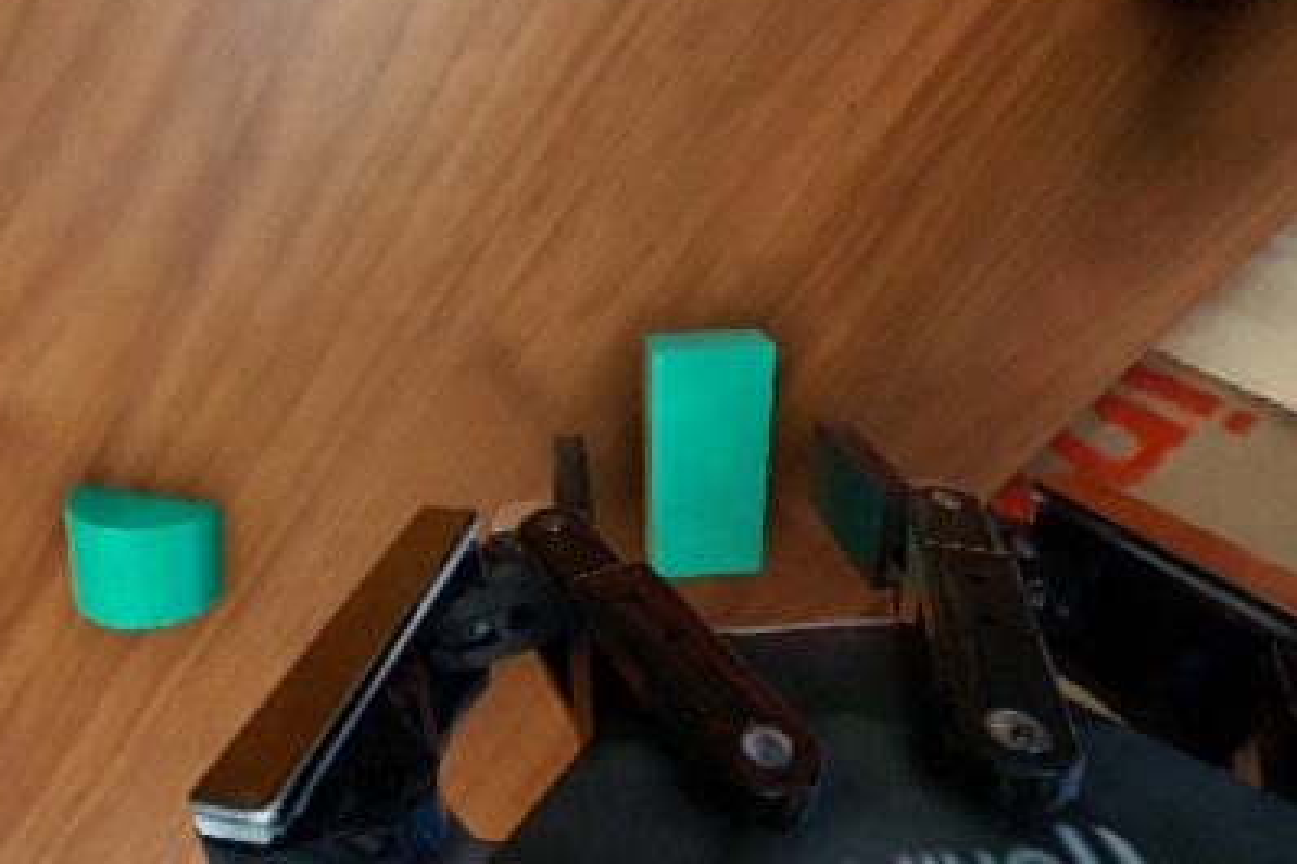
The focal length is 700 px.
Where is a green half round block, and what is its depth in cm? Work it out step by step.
Pixel: (112, 555)
Endpoints: (143, 492), (143, 628)
Size in the image = 628 - 492 = 136 px
Real size ≈ 3.4 cm
Distance from the camera = focal length × real size / size in the image = 700 × 3.4 / 136 = 17.5 cm
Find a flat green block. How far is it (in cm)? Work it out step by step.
Pixel: (699, 445)
Endpoints: (708, 329), (708, 573)
Size in the image = 573 - 329 = 244 px
Real size ≈ 6.2 cm
Distance from the camera = focal length × real size / size in the image = 700 × 6.2 / 244 = 17.8 cm
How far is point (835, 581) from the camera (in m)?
0.202
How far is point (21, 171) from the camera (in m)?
0.153
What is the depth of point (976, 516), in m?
0.116
